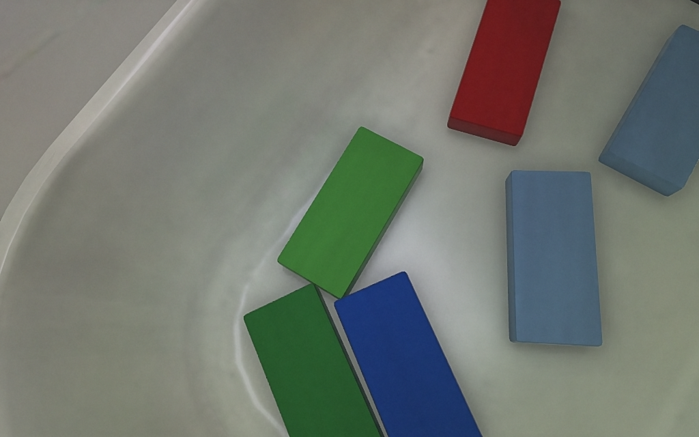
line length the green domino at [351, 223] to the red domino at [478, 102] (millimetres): 47
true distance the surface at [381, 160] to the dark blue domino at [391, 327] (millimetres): 43
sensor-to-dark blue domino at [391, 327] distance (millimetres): 118
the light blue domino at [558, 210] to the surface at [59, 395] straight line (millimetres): 112
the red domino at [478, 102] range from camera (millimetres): 130
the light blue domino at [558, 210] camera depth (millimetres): 121
